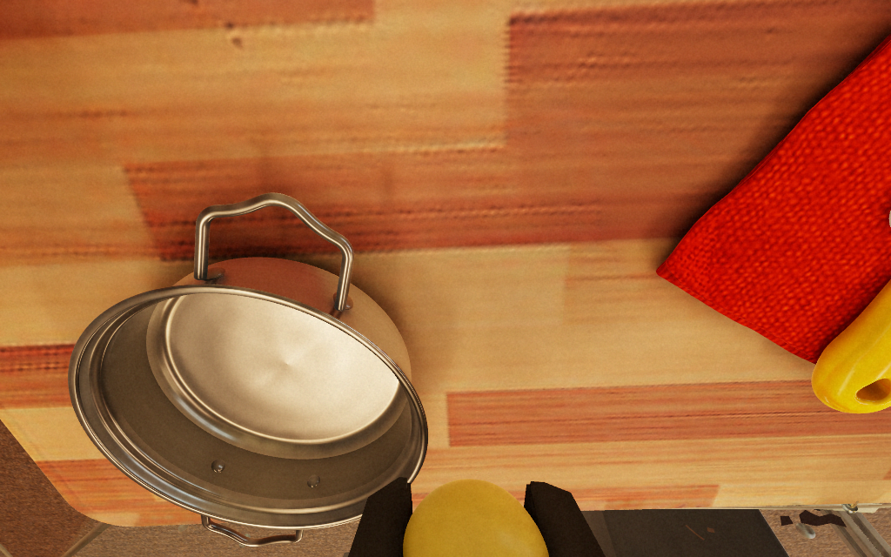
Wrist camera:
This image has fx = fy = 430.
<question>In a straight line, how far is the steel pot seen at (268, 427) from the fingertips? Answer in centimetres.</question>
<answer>I'd put it at 9.2 centimetres.</answer>
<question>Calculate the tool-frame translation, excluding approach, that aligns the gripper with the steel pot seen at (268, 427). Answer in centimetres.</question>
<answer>The gripper should go 7.4 centimetres left and 2.5 centimetres down.</answer>
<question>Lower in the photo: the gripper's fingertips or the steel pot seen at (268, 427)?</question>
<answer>The gripper's fingertips are lower in the photo.</answer>
